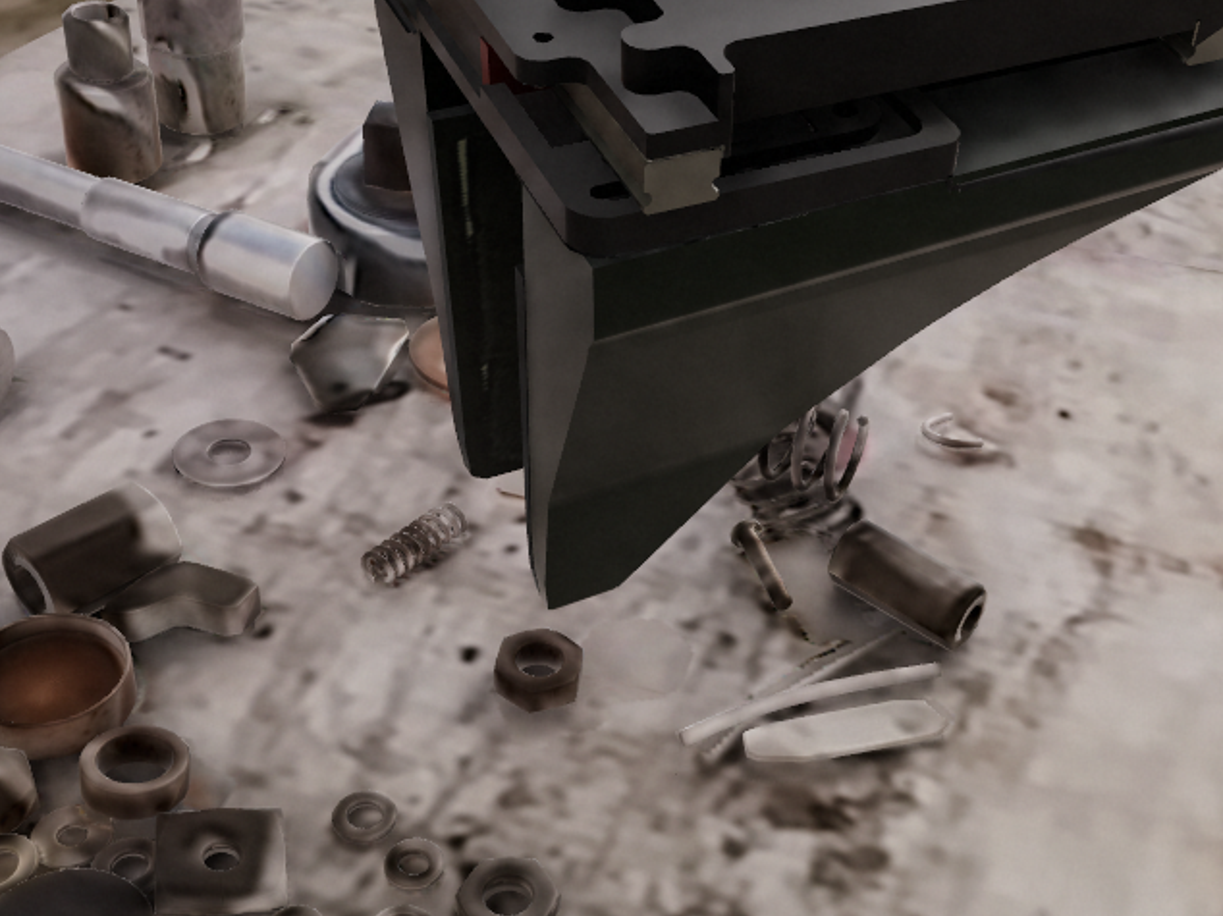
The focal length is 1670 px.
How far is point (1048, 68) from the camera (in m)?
0.224
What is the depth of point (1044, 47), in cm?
20.1
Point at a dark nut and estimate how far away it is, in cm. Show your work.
Location: (570, 654)
Edge pixels: (495, 659), (580, 680)
Size in the image = √((580 − 495)² + (680 − 659)²) = 88 px
Actual size ≈ 1.5 cm
Distance from the camera = focal length × actual size ÷ size in the image = 1670 × 1.5 ÷ 88 = 28.5 cm
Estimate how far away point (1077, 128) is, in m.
0.214
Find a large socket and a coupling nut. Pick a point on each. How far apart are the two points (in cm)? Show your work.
Large socket: pixel (199, 16), depth ≈ 38.8 cm
Coupling nut: pixel (853, 562), depth ≈ 30.5 cm
Difference in the image plane ≈ 19.4 cm
Depth difference = 38.8 − 30.5 = 8.3 cm
Straight-line distance = √(difference in the image plane² + depth difference²) = √(19.4² + 8.3²) = 21.1 cm
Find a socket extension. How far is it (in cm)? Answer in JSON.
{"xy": [280, 263], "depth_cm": 34.2}
